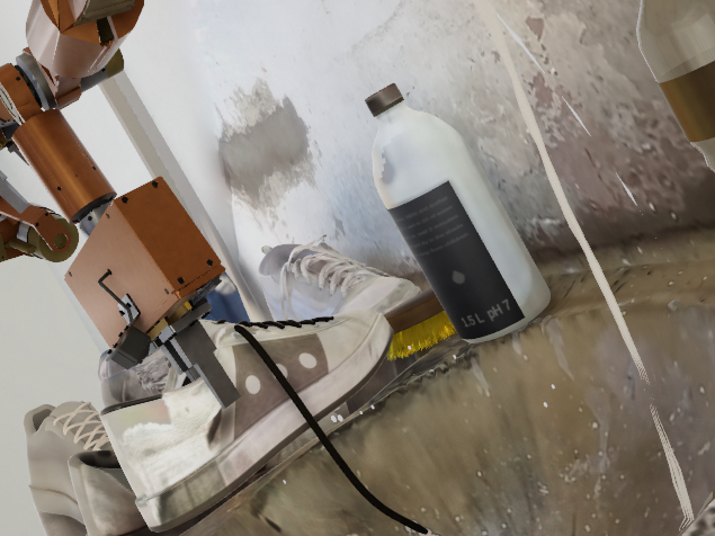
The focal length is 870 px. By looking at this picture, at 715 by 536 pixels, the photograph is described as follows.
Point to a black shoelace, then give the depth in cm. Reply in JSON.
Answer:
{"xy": [256, 348], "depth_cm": 67.7}

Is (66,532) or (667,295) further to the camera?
(66,532)

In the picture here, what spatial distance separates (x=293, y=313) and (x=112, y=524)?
0.399 m

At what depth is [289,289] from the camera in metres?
1.078

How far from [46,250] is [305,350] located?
527mm

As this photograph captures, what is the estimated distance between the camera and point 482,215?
776 millimetres

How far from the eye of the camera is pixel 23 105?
2.112 ft

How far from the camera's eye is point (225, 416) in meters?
0.648

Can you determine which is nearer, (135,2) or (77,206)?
(135,2)

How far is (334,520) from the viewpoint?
76.3 centimetres

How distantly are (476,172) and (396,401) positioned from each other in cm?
22.0

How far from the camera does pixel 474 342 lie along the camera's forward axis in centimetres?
81.3

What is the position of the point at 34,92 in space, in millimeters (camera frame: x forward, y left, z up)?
(651, 250, 135)

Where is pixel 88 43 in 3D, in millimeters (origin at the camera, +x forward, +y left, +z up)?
(480, 153, 128)

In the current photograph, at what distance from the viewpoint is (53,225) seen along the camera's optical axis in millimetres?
1085

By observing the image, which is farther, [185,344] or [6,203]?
[6,203]

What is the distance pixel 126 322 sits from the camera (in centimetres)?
66.0

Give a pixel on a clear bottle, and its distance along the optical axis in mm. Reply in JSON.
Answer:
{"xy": [705, 85], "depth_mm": 461}

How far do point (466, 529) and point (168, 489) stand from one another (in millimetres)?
274

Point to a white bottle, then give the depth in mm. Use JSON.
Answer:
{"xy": [428, 188], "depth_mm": 766}
